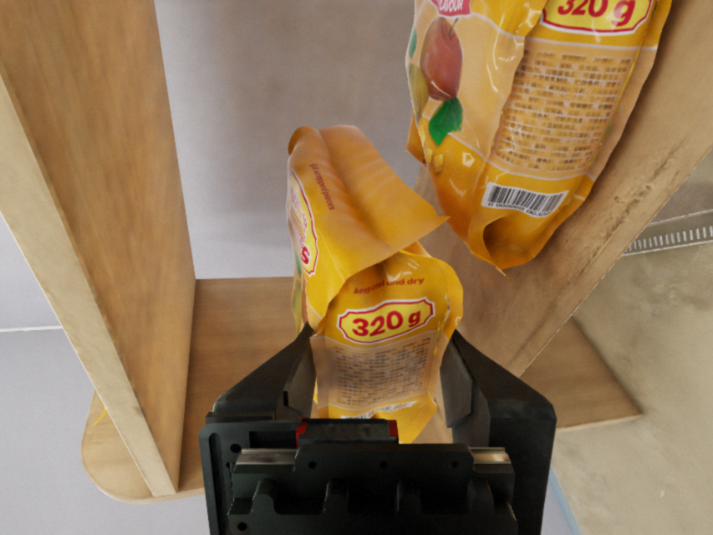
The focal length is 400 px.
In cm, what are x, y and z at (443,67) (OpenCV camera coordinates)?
(4.3, -9.8, 19.3)

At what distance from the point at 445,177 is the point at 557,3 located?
0.079 metres

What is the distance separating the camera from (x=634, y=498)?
391mm

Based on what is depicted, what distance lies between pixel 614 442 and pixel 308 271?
416 millimetres

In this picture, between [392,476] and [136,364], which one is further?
[136,364]

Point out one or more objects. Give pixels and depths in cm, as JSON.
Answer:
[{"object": "orange candy bag", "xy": [370, 258], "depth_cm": 14.2}]

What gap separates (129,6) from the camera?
18.5cm

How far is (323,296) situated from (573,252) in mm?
128

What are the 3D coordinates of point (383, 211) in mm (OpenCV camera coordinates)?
(11, -23, 164)

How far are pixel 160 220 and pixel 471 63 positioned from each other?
0.622 feet

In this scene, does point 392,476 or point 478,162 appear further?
point 478,162

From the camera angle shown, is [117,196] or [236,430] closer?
[236,430]

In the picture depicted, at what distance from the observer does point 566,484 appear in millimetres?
477

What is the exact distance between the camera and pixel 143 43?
211 millimetres

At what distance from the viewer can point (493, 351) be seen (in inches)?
10.49

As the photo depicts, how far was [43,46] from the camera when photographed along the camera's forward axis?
10.4 cm

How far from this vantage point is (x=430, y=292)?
16.2cm

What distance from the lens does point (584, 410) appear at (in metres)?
0.371
